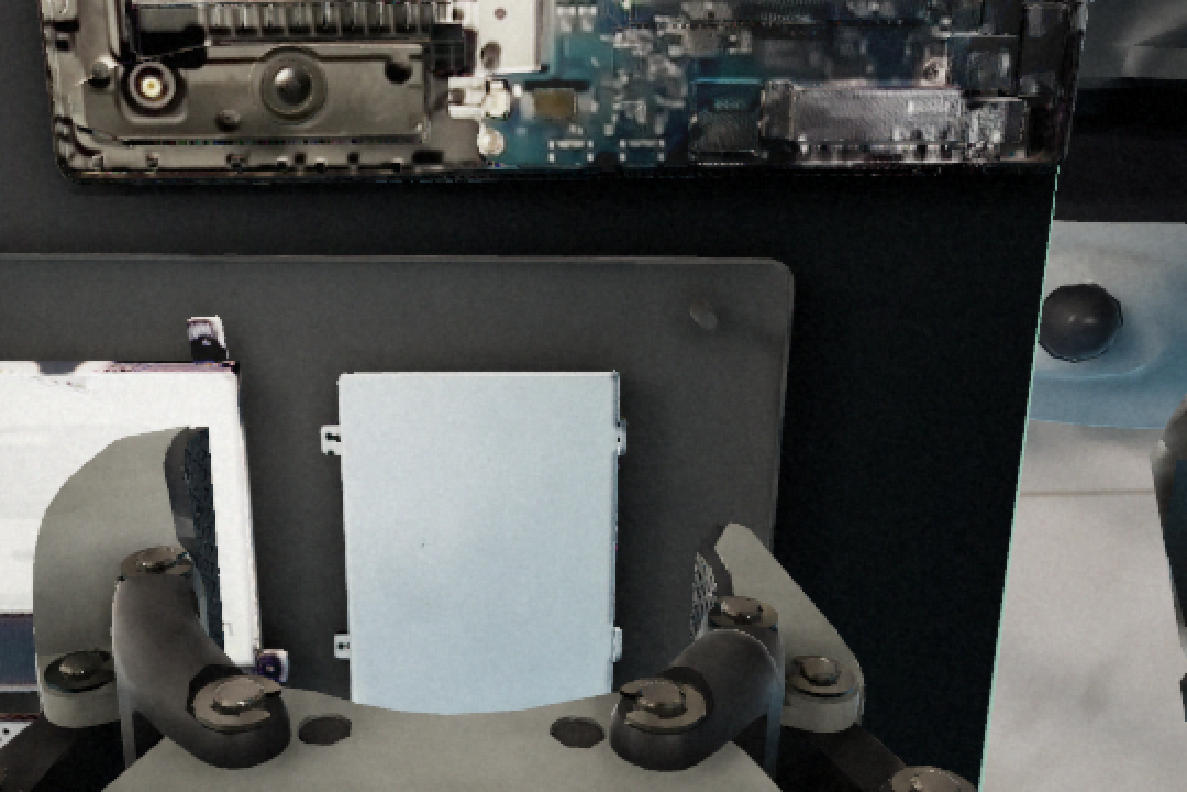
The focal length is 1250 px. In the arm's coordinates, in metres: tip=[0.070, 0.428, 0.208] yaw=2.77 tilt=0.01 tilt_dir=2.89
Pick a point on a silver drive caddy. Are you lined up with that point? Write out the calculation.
Silver drive caddy: at (482, 478)
Going straight down, the gripper lands at: (464, 348)
Error right in the image ≈ 0.005 m
Error up in the image ≈ -0.034 m
Image right, in the arm's axes = (cos(yaw), sin(yaw)) = (cos(2.77), sin(2.77)) = (-0.932, 0.363)
Image up, in the arm's axes = (-sin(yaw), cos(yaw)) = (-0.363, -0.932)
Move = error right × image right + error up × image up = 0.005 × (-0.932, 0.363) + (-0.034) × (-0.363, -0.932) = (0.008, 0.034) m
Target = tip + move = (0.070, 0.428) + (0.008, 0.034) = (0.078, 0.462) m
Distance to move = √(0.008² + 0.034²) = 0.035 m
Lined up (within 0.02 m)? 0.035 ≥ 0.02, so no
